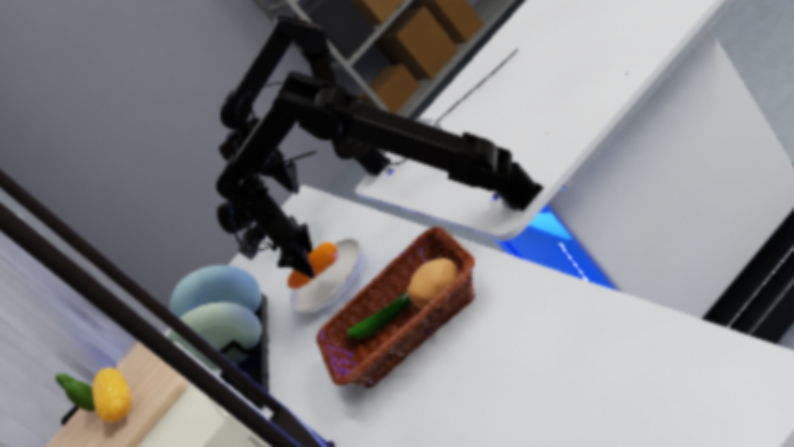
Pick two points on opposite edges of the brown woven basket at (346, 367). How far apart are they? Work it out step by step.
Actual size ~ 29.1 cm
Edges: (329, 374), (466, 249)
Size in pixels = sqrt((466 - 329)**2 + (374 - 249)**2) = 185 px
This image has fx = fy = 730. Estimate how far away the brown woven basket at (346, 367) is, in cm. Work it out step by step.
Depth = focal length * actual size / size in pixels = 730 * 29.1 / 185 = 114.8 cm
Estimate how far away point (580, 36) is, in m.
1.53
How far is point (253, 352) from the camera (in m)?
1.50
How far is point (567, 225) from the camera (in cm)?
141.5
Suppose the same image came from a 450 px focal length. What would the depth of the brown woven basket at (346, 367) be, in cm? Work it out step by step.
Depth = focal length * actual size / size in pixels = 450 * 29.1 / 185 = 70.8 cm
